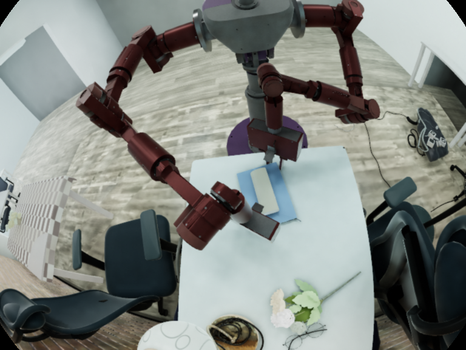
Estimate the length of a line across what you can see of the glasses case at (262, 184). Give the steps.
Real size ≈ 15.4 cm
Edge pixels: (257, 168), (271, 213)
Apparent size = sqrt((271 - 257)^2 + (213 - 168)^2) = 47 px
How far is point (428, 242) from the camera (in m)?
0.573
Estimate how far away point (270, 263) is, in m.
0.505
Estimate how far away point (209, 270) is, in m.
0.531
